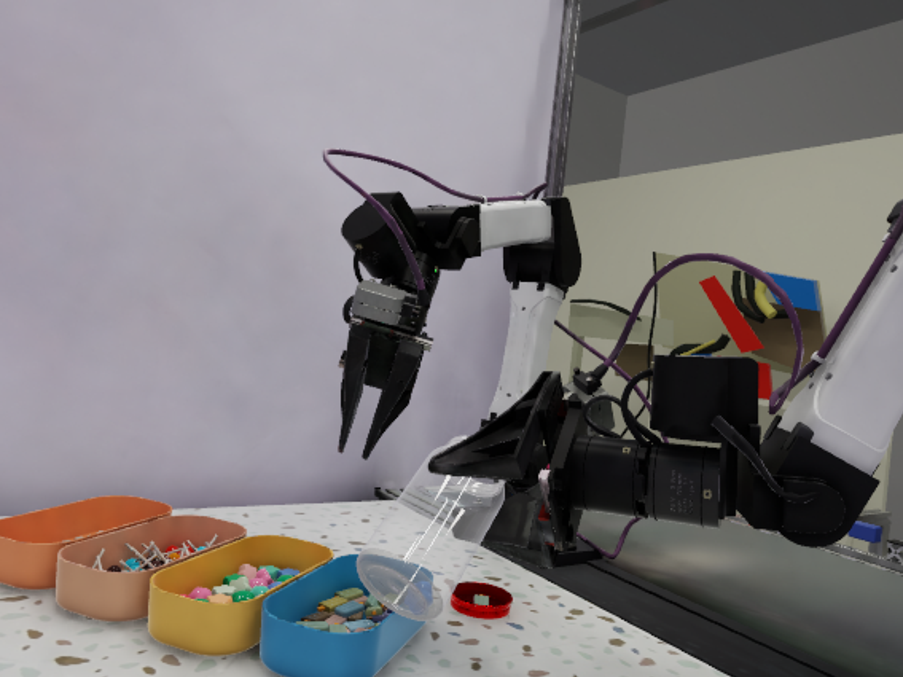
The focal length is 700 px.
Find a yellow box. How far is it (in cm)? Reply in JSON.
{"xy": [168, 604], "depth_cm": 55.9}
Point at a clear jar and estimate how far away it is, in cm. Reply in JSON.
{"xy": [397, 559], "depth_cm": 47.4}
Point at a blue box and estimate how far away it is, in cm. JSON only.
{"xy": [281, 610], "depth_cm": 59.1}
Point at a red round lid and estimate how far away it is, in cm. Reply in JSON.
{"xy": [484, 612], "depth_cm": 69.2}
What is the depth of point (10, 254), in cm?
88.0
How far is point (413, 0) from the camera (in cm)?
119.2
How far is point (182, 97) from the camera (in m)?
0.989
